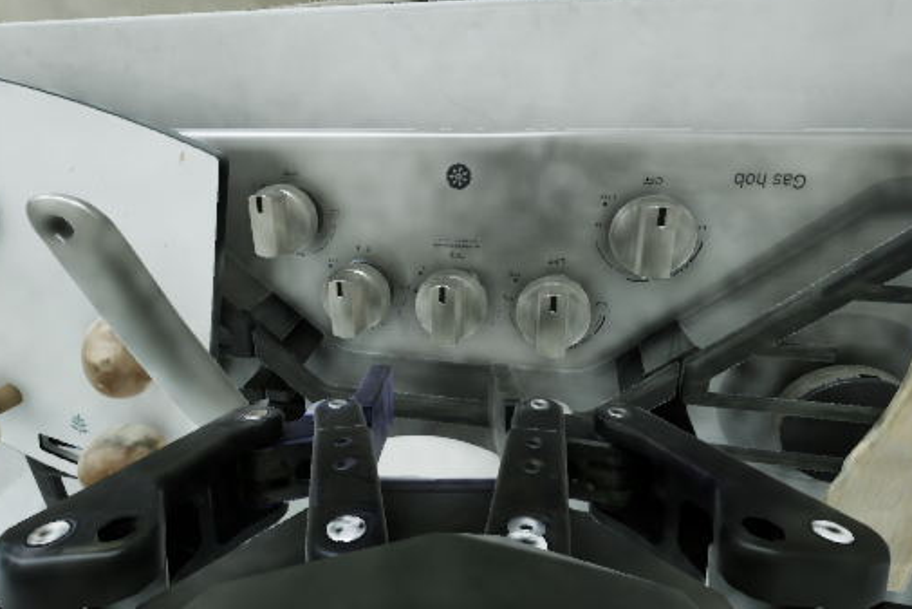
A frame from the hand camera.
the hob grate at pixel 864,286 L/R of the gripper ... right
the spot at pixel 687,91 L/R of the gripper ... right
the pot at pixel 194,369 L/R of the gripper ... left
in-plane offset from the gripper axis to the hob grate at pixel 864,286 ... right: 205 mm, up: 25 mm
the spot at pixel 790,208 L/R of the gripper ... right
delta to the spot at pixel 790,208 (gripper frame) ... right: 189 mm, up: 62 mm, forward: 104 mm
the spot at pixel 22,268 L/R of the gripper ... left
